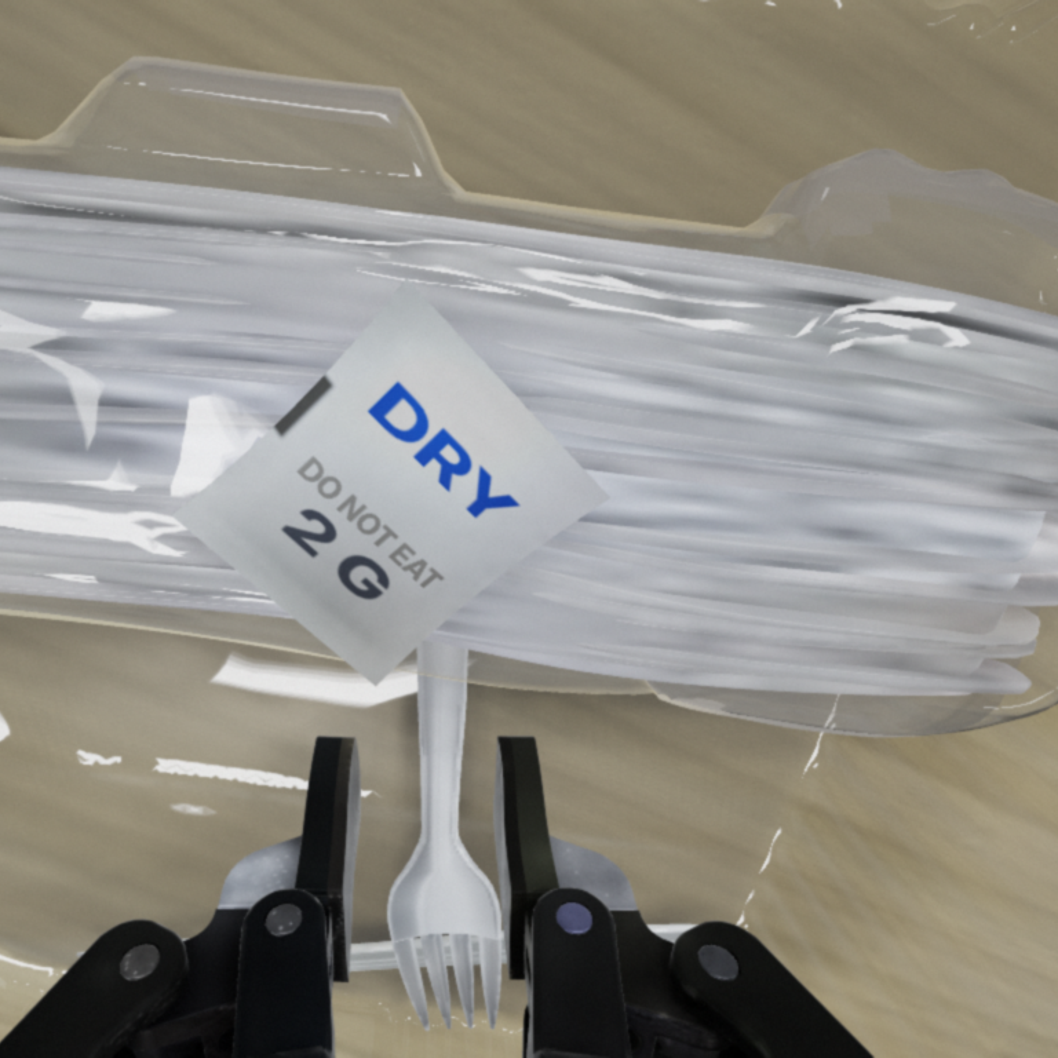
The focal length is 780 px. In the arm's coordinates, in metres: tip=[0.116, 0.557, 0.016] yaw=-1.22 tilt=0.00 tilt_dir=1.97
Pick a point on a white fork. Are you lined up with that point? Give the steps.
White fork: at (433, 869)
Where the gripper would land: (424, 735)
Error right in the image ≈ 0.002 m
Error up in the image ≈ -0.040 m
Image right, in the arm's axes = (cos(yaw), sin(yaw)) = (cos(-1.22), sin(-1.22)) = (0.344, -0.939)
Image up, in the arm's axes = (-sin(yaw), cos(yaw)) = (0.939, 0.344)
Move = error right · image right + error up · image up = 0.002 · (0.344, -0.939) + (-0.040) · (0.939, 0.344) = (-0.037, -0.016) m
Target = tip + move = (0.116, 0.557) + (-0.037, -0.016) = (0.079, 0.541) m
Distance to move = √((-0.037)² + (-0.016)²) = 0.040 m
Lined up (within 0.02 m)? 0.040 ≥ 0.02, so no
